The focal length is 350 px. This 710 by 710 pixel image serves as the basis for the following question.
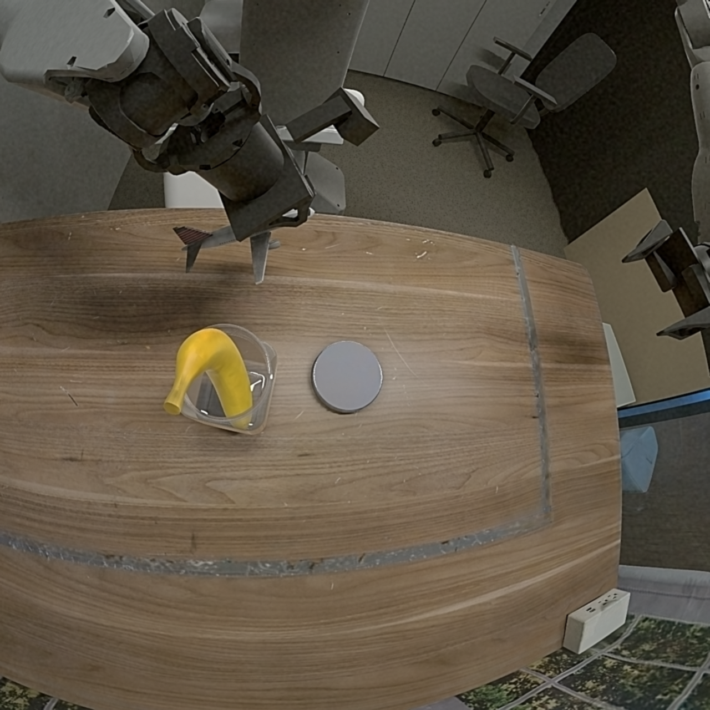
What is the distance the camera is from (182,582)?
1.024 ft

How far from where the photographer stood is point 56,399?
32.4cm

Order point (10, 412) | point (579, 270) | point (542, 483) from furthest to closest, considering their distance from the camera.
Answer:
point (579, 270), point (542, 483), point (10, 412)

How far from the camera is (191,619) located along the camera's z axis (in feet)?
0.99

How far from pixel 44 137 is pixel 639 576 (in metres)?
1.99

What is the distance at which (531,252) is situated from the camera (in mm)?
574

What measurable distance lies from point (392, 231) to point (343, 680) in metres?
0.64

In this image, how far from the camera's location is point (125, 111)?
117mm

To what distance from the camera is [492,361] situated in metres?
0.49

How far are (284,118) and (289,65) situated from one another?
12.4cm

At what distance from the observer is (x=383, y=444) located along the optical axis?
416mm

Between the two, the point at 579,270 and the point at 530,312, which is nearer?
the point at 530,312

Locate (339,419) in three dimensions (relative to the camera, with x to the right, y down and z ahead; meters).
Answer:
(-0.019, 0.076, 0.411)

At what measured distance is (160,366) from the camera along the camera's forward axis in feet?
1.22

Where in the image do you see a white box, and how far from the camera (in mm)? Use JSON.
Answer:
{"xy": [609, 614], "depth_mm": 377}

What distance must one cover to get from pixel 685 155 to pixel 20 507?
248.2 centimetres

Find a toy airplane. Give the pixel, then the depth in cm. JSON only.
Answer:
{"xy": [188, 234], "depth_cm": 28.1}

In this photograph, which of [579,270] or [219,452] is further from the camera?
[579,270]

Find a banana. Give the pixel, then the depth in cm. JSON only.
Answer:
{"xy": [219, 365], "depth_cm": 27.0}

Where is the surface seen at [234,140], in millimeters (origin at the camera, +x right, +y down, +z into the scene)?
(-72, -129, 175)
